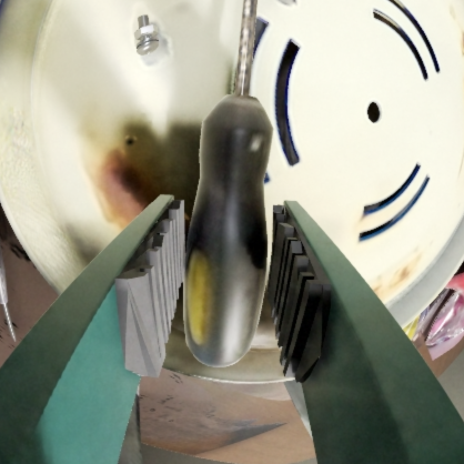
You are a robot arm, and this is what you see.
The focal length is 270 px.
What direction, left or right, puts the gripper in line with the small screw seen at [142, 47]? Left
Range to the small screw seen at [142, 47] (millimetres)? 64 mm
up/down in my cam frame to face the small screw seen at [142, 47] Up
